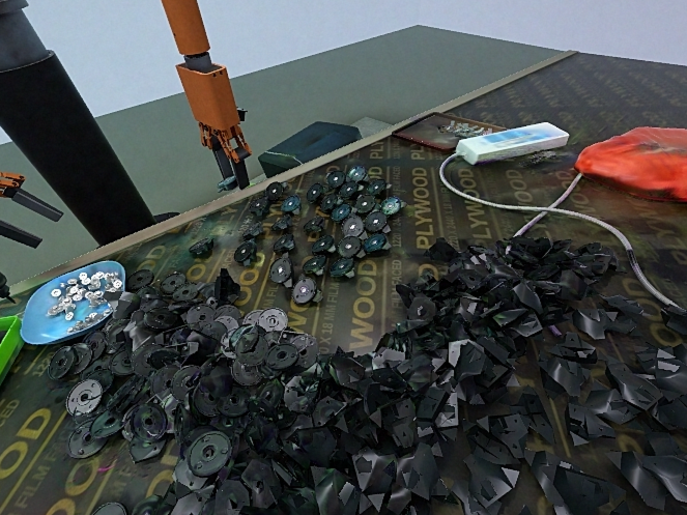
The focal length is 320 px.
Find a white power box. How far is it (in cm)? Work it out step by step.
Pixel: (485, 145)
Edges: (466, 152), (565, 132)
Span in the image = √((565 − 466)² + (152 − 132)²) = 101 px
Physical span ≈ 24.5 cm
Distance from the camera = focal length × physical span / span in the image = 320 × 24.5 / 101 = 77.6 cm
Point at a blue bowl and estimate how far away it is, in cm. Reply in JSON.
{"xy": [35, 320], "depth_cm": 48.5}
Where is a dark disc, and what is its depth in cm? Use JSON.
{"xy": [102, 428], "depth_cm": 37.2}
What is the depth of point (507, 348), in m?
0.362
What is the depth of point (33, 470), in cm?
36.0
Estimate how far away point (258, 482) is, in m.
0.296
